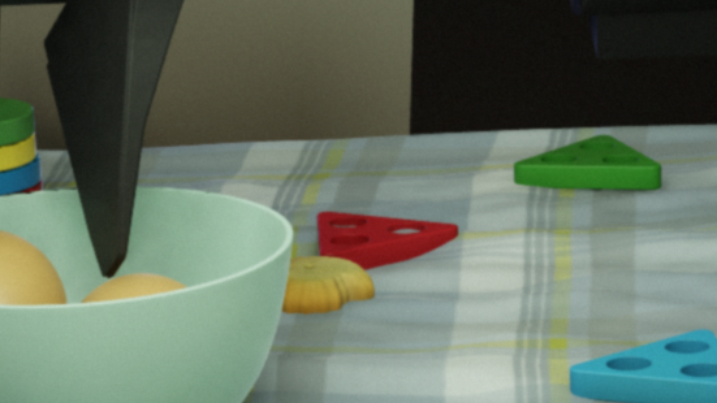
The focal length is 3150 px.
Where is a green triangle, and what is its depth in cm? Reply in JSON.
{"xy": [609, 169], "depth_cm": 110.2}
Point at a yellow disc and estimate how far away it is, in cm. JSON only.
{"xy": [9, 160], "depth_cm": 109.8}
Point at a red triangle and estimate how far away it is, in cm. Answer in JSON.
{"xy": [345, 242], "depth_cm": 103.0}
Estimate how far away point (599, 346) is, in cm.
92.6
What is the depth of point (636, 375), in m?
0.877
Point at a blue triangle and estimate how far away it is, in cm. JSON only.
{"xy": [636, 376], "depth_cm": 87.7}
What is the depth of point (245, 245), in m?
0.884
